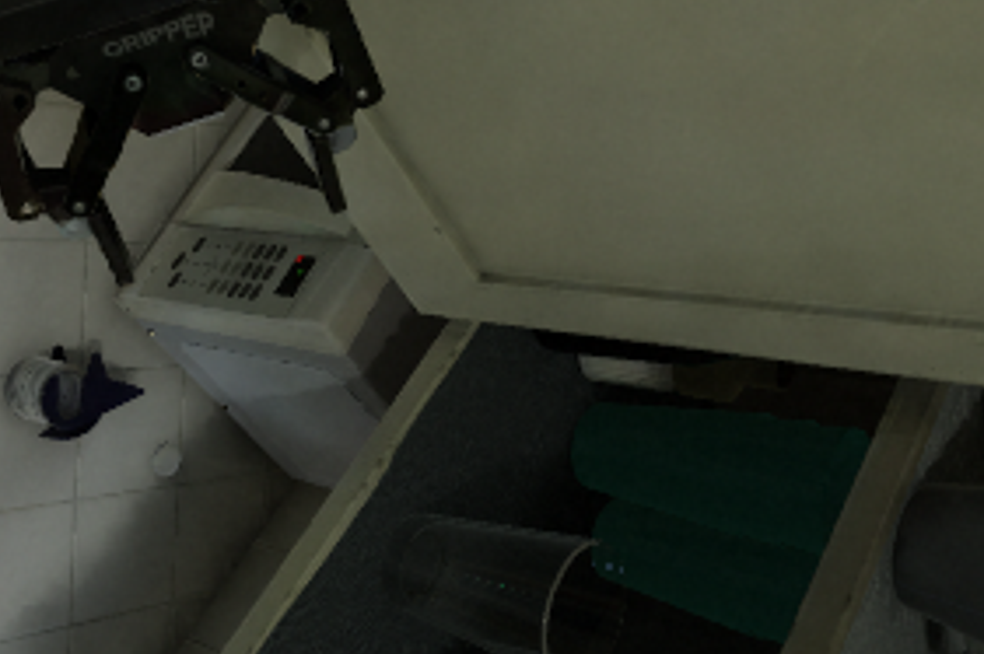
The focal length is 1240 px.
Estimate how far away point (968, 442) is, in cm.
68.2
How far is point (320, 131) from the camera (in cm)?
48.7
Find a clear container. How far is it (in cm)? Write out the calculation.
Location: (516, 589)
Edge pixels: (397, 524), (619, 632)
Size in pixels = sqrt((619 - 397)**2 + (632 - 524)**2) = 247 px
Real size ~ 15.0 cm
Distance from the camera = focal length * real size / size in pixels = 1240 * 15.0 / 247 = 75.3 cm
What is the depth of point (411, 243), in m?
0.751
